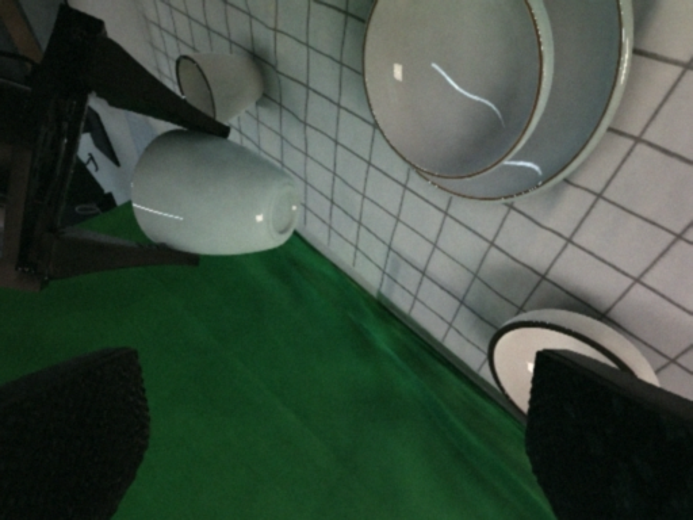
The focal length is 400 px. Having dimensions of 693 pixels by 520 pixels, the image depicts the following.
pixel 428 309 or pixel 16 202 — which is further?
pixel 428 309

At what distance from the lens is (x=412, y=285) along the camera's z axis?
1.404 ft

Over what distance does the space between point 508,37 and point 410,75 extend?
70mm

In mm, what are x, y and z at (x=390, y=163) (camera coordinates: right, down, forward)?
(41, -89, 369)

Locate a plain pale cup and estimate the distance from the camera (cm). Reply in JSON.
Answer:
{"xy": [237, 206], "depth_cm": 20.6}

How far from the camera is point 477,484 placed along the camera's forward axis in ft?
1.284

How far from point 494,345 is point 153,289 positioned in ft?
1.357

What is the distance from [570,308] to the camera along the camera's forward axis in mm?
304

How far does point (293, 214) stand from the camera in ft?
0.777

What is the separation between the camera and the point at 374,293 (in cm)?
49.7

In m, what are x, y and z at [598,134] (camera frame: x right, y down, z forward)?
(0.136, -0.068, 0.217)

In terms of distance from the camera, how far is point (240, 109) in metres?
0.442

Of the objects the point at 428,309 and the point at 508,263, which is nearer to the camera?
the point at 508,263

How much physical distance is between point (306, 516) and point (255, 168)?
0.308 m

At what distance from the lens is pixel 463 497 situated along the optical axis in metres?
0.369

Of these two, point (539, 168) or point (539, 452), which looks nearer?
point (539, 452)

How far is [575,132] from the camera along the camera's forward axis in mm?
231

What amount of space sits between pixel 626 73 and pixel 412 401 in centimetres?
34.7
